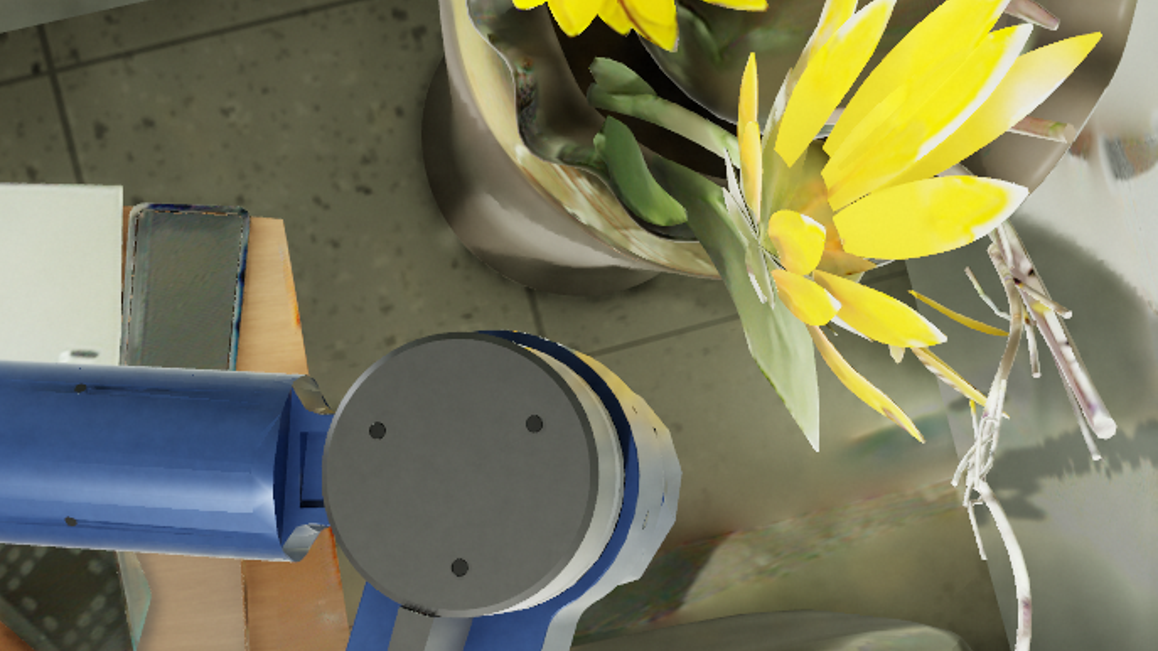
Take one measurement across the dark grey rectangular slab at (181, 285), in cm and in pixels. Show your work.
True size ≈ 5.9 cm
Edge pixels: (124, 282), (244, 290)
Size in the image = √((244 - 124)² + (290 - 282)²) = 120 px
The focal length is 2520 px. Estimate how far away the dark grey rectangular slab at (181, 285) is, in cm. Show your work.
Distance from the camera = focal length × true size / size in the image = 2520 × 5.9 / 120 = 123.9 cm
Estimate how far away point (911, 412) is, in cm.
209.1
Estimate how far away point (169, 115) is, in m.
2.04
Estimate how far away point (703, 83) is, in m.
1.30
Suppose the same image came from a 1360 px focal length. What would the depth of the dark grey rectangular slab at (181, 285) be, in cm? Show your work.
Distance from the camera = focal length × true size / size in the image = 1360 × 5.9 / 120 = 66.9 cm
